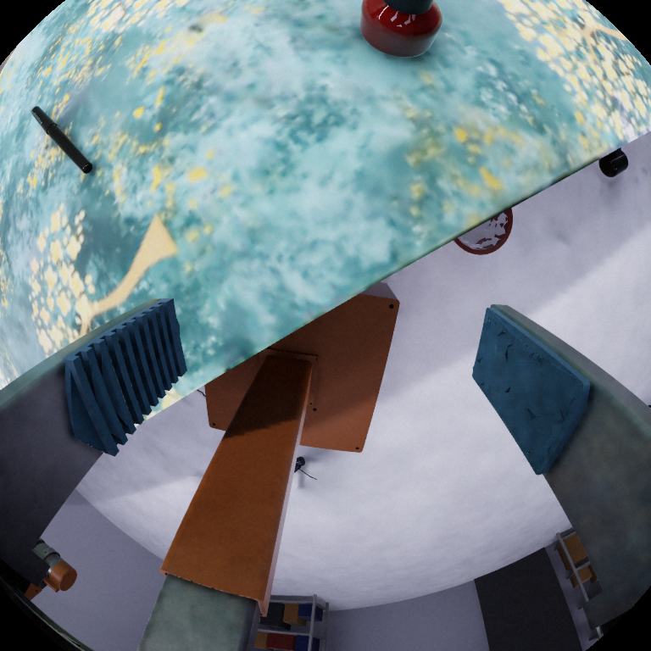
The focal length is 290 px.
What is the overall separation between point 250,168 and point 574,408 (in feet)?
0.58

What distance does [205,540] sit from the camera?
285 mm

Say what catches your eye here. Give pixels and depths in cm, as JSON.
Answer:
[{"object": "red ink bottle", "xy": [377, 14], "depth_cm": 8.3}, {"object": "black pen barrel", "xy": [82, 165], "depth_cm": 13.6}]

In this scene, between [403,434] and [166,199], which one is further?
[403,434]

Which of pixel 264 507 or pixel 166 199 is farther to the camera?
pixel 264 507

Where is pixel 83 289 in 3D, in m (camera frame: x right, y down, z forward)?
(-0.205, -0.031, 0.181)

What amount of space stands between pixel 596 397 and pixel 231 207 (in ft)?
0.59

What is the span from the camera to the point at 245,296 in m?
0.18

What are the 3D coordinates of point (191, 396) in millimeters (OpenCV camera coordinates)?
(-628, 333, 1224)

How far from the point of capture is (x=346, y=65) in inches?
4.75

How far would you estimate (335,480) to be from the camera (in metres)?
1.36

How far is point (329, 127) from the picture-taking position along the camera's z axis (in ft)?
0.45

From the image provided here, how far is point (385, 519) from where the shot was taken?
1.49m

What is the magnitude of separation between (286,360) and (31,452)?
77.1 centimetres

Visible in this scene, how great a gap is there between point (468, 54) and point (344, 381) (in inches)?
31.82

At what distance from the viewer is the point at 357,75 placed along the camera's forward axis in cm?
12.3

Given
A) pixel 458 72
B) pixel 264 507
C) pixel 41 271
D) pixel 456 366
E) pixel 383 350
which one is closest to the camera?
pixel 458 72

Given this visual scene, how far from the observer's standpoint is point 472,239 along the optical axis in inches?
30.40
